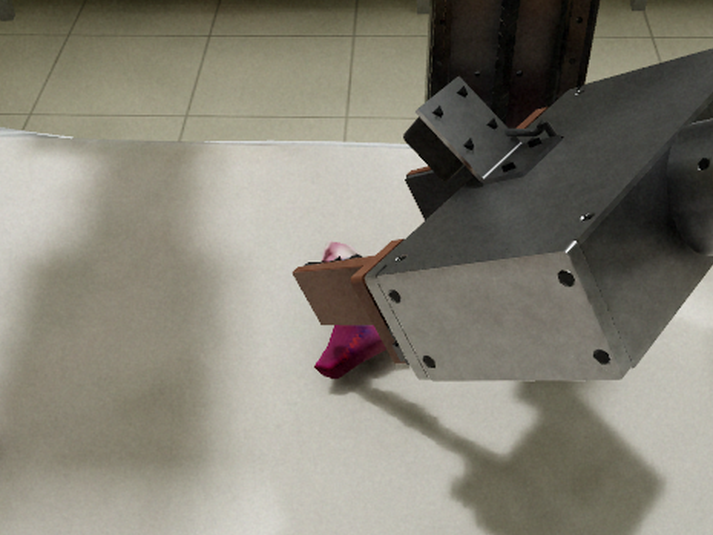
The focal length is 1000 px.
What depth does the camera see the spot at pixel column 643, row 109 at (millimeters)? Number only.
350
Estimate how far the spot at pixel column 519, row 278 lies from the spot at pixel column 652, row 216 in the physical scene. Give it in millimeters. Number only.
47
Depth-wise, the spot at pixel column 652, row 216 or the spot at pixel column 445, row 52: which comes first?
spot at pixel column 652, row 216
